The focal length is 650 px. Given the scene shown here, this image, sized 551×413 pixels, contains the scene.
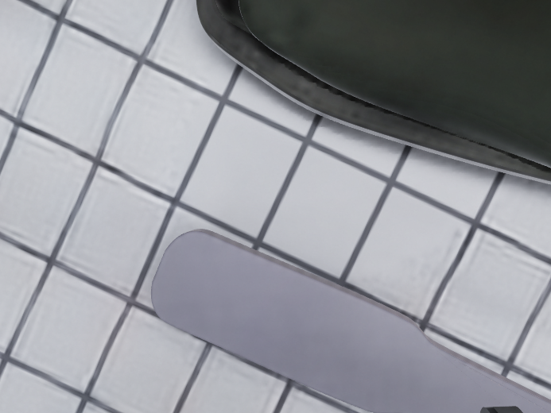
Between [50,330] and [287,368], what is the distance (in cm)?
11.3

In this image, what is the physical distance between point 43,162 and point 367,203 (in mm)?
139

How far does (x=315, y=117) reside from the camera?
0.877 ft

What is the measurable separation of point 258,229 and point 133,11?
10.5cm

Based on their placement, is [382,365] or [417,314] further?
[417,314]

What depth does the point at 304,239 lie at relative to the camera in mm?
270

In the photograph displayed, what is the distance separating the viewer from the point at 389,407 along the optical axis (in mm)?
230

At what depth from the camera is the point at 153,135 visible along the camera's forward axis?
0.27m

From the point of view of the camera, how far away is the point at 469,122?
22.3 centimetres

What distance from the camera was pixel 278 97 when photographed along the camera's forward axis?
0.27 m

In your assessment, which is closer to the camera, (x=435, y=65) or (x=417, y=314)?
(x=435, y=65)

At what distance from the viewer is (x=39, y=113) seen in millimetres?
276

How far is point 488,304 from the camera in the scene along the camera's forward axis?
0.870 feet

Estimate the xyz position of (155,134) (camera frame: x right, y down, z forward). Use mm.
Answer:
(-51, -30, 273)

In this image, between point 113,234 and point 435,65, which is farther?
point 113,234

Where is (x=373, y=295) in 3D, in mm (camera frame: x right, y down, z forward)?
(41, 37, 269)

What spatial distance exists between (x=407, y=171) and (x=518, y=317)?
0.248 ft
